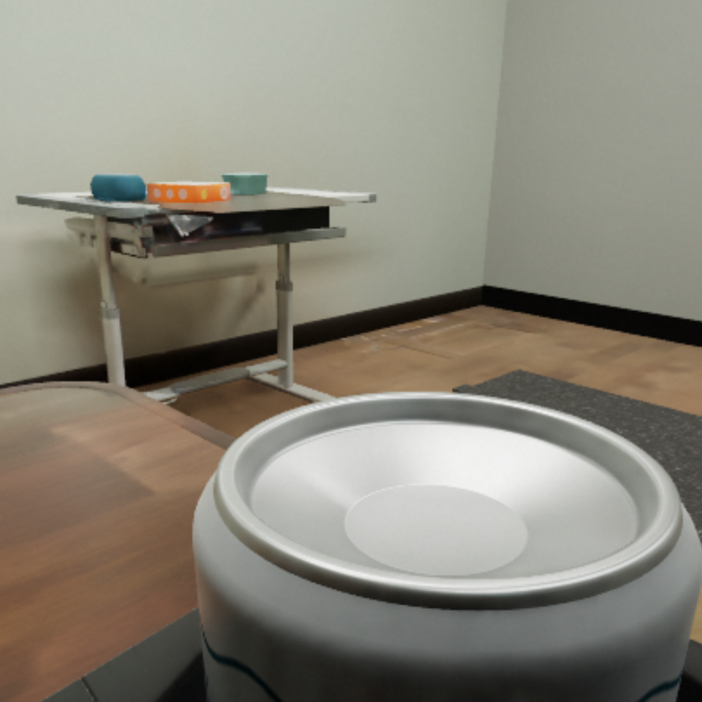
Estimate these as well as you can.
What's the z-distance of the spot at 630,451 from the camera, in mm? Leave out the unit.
76
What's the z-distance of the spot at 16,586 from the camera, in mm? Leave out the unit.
203
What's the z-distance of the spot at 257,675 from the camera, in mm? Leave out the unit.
57
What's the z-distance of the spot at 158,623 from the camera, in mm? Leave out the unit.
188
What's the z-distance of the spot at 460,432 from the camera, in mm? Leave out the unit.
91
